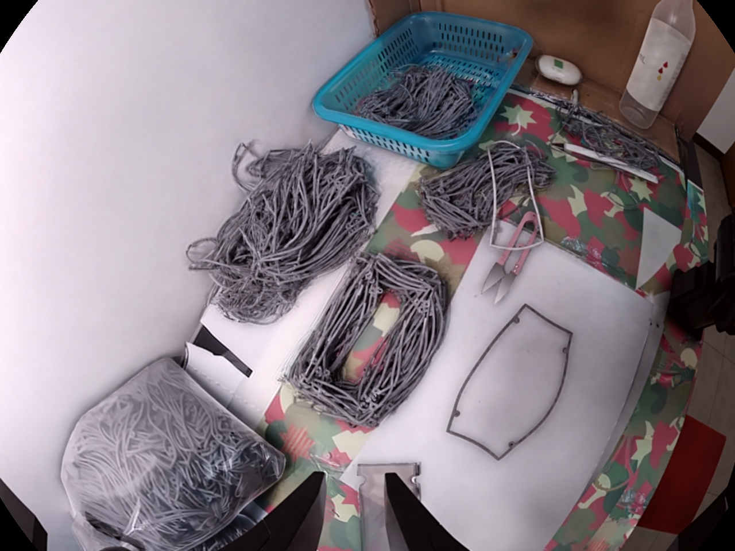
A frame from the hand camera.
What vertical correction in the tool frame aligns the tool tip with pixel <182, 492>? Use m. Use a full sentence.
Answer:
The gripper's vertical error to pixel <182, 492>, expressed in its own frame, is 0.093 metres down.
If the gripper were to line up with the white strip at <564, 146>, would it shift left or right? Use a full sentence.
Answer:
With respect to the fingers, the white strip at <564, 146> is located on the right.
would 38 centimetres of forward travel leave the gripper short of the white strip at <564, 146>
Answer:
no
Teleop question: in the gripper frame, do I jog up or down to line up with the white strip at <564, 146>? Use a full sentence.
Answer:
For pointing at the white strip at <564, 146>, the required vertical shift in the gripper's own frame is up.
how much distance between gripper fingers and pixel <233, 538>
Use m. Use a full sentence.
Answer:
The straight-line distance between the gripper tips and pixel <233, 538> is 0.232 metres.
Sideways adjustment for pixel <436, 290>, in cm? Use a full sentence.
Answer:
For the fingers to line up with pixel <436, 290>, the hand should shift 6.4 centimetres right.
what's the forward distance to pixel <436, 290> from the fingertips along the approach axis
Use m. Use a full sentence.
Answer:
Pixel <436, 290> lies ahead of the gripper tips, along the gripper axis, by 0.166 metres.
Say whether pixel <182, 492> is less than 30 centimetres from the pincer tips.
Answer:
yes
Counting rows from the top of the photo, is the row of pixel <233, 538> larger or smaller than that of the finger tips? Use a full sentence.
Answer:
The row number is larger for pixel <233, 538>.
